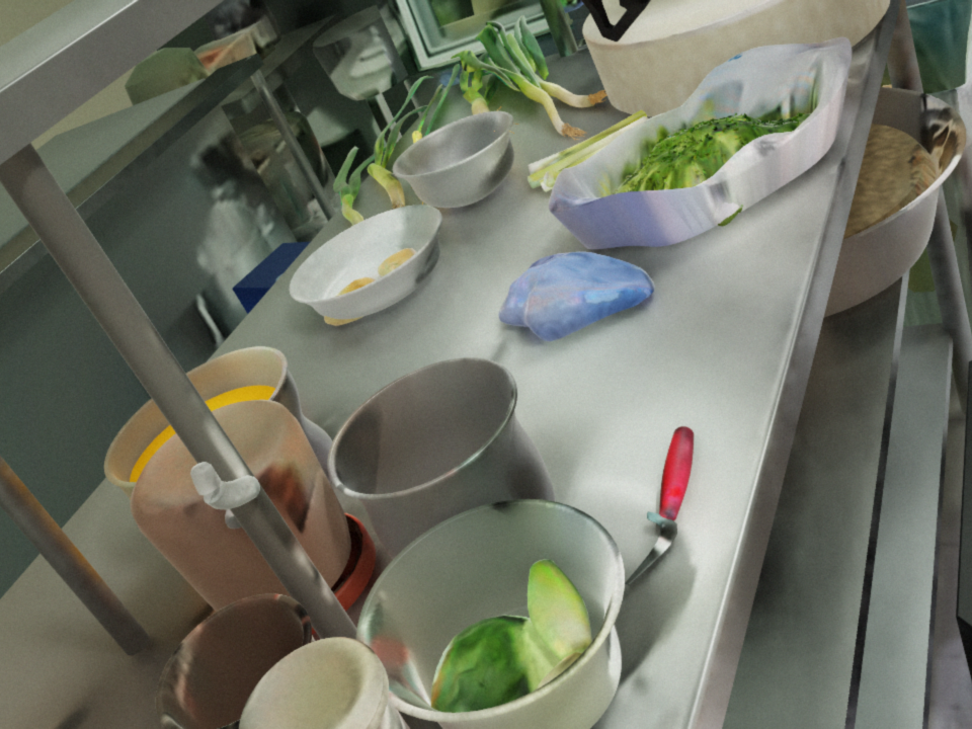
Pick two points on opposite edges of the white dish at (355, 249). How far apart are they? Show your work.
Real span ~ 18.6 cm
Edge pixels: (299, 301), (439, 232)
Span in the image = sqrt((439 - 299)**2 + (301 - 232)**2) = 156 px
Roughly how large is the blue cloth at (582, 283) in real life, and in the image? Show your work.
Real span ~ 14.1 cm
Edge pixels: (500, 320), (630, 263)
Span in the image = sqrt((630 - 500)**2 + (320 - 263)**2) = 142 px
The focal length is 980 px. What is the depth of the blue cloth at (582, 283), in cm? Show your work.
Depth = focal length * real span / span in the image = 980 * 14.1 / 142 = 97.3 cm
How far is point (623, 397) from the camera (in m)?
0.84
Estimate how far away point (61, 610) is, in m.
0.98
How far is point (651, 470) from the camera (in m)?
0.75
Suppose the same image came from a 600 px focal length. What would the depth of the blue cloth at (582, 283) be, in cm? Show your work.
Depth = focal length * real span / span in the image = 600 * 14.1 / 142 = 59.6 cm
